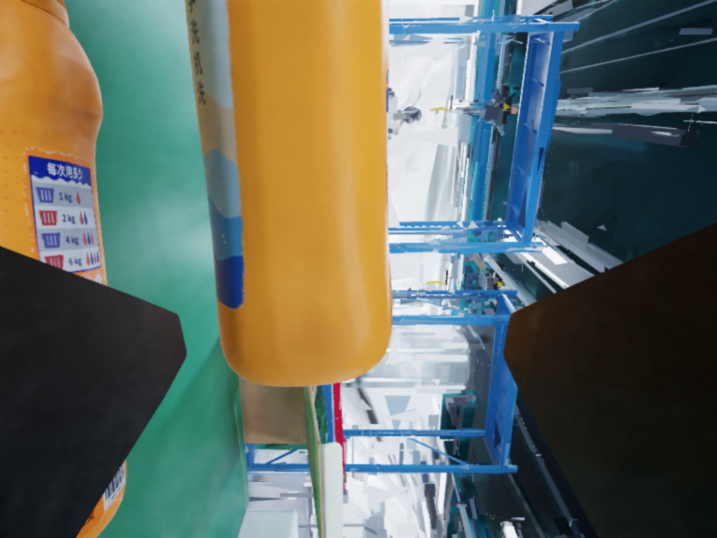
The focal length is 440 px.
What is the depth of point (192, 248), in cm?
52.0
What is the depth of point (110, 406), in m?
0.073
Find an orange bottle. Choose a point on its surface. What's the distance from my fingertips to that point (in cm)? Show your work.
Where the fingertips would meet: pixel (345, 332), depth ≈ 10.1 cm
Orange bottle: pixel (304, 58), depth ≈ 12.0 cm
Ahead = object depth − fingertip depth = 12.0 − 10.1 = 1.9 cm
Right of the fingertips ≈ -1.2 cm
Down from the fingertips ≈ -7.2 cm
Distance = √(ahead² + right² + down²) = √(1.9² + (-1.2)² + (-7.2)²) = 7.5 cm
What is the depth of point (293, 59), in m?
0.120
